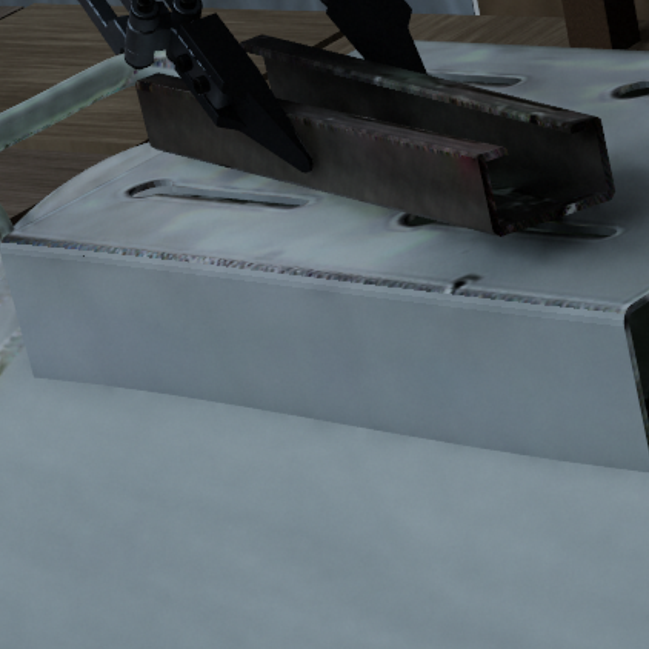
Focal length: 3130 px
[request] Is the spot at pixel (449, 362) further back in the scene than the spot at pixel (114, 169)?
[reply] Nope
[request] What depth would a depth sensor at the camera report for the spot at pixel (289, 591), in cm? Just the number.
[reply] 92.3
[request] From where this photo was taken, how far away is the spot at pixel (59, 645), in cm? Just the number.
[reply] 99.3
